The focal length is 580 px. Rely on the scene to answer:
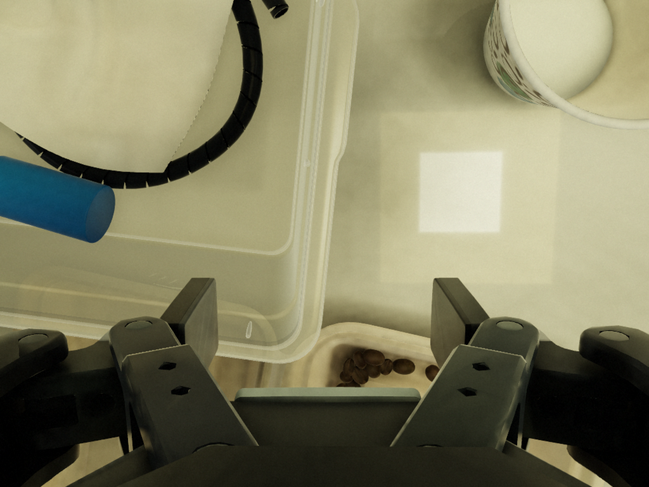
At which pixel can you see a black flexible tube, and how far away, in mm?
(276, 12), 258 mm

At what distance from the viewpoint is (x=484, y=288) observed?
314 mm

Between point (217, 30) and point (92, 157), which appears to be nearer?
point (217, 30)

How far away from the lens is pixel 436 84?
29.7 cm

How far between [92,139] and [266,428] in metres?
0.265

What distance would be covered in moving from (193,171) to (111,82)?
0.203 feet

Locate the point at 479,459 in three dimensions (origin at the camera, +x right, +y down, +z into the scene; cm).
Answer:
(1.0, 1.4, 3.7)

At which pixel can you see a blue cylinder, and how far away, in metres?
[55,208], 0.292 metres

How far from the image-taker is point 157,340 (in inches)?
4.34

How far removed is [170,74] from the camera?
297mm

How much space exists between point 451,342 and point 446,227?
0.177 m

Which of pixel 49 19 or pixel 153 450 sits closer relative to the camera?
pixel 153 450

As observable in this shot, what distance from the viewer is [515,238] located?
0.307 m

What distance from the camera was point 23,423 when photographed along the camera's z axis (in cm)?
11.3

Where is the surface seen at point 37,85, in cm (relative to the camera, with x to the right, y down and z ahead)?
(-15.0, -8.3, 30.3)

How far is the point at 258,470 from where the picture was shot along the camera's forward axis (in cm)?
3.4

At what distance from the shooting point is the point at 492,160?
301mm

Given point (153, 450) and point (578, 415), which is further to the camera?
point (578, 415)

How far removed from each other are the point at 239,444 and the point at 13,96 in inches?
11.71
